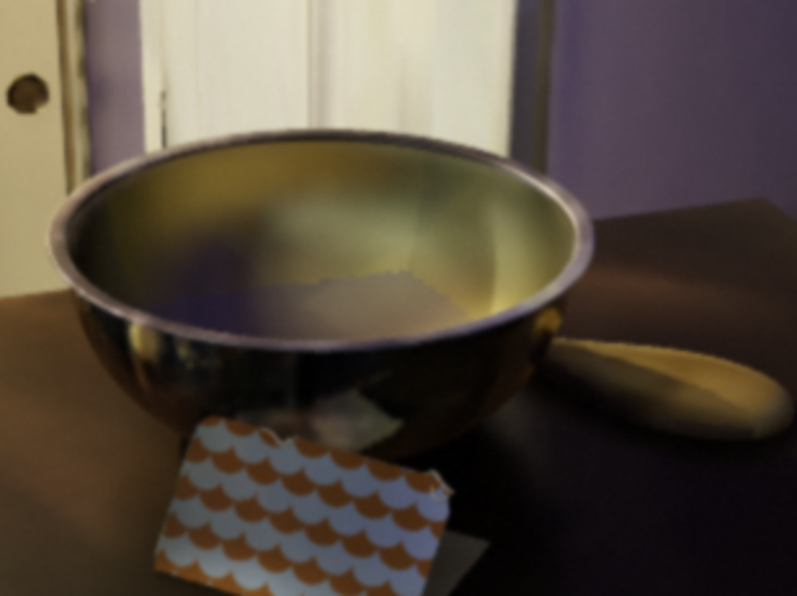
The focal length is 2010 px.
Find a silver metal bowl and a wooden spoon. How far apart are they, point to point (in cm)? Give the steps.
Silver metal bowl: pixel (181, 303), depth: about 80.1 cm
Wooden spoon: pixel (599, 370), depth: about 76.0 cm
Gap in the image plane: about 16.0 cm
Depth gap = 80.1 - 76.0 = 4.1 cm
Total distance = sqrt(gap in the image plane^2 + depth gap^2) = sqrt(16.0^2 + 4.1^2) = 16.5 cm
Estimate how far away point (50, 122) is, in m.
2.802
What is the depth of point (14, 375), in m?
0.796
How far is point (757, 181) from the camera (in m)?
0.980
